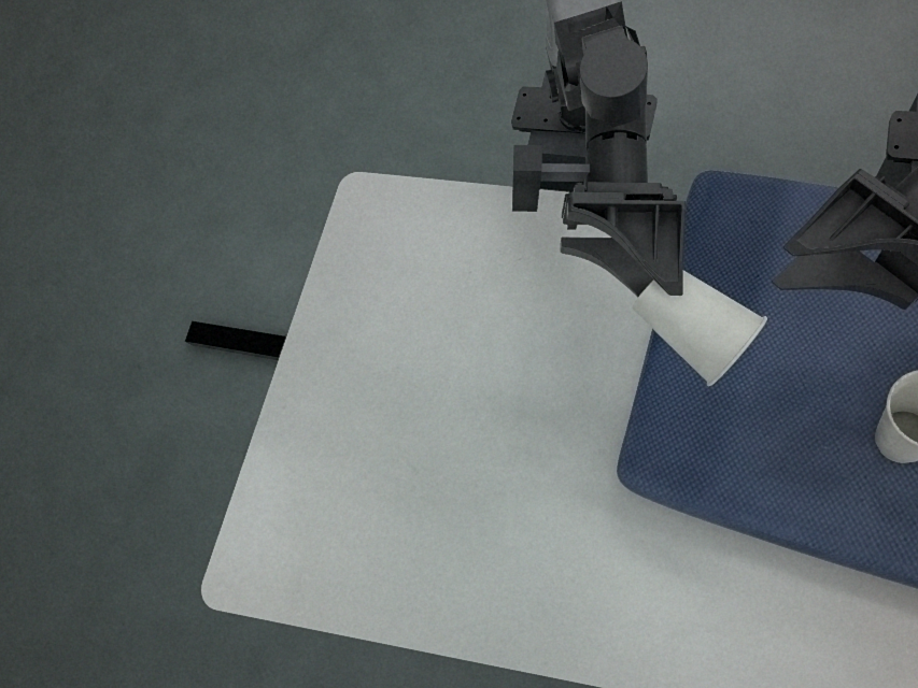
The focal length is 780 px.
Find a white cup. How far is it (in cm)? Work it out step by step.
Pixel: (720, 321)
Endpoints: (670, 344), (722, 293)
Size in the image = √((722 - 670)² + (344 - 293)²) = 73 px
True size ≈ 6.3 cm
Distance from the camera = focal length × true size / size in the image = 780 × 6.3 / 73 = 67.3 cm
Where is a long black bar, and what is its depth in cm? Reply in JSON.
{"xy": [199, 339], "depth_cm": 192.2}
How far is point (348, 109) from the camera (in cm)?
210.4
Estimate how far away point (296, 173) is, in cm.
206.9
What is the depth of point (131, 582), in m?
1.789
